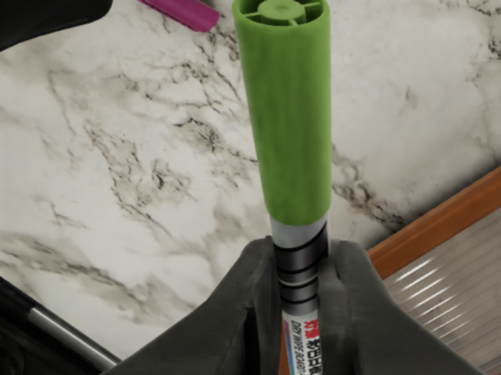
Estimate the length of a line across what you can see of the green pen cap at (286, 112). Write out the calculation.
Actual size ≈ 1.1 cm
Endpoints: (248, 113), (331, 112)
Apparent size = sqrt((331 - 248)^2 + (113 - 112)^2) = 83 px
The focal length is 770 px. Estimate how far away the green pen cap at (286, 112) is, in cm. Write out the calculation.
Depth = focal length * actual size / apparent size = 770 * 1.1 / 83 = 10.2 cm
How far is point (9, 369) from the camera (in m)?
0.451
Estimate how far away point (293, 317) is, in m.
0.150
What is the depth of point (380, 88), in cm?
39.6
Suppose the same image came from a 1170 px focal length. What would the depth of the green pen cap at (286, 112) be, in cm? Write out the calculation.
Depth = focal length * actual size / apparent size = 1170 * 1.1 / 83 = 15.5 cm
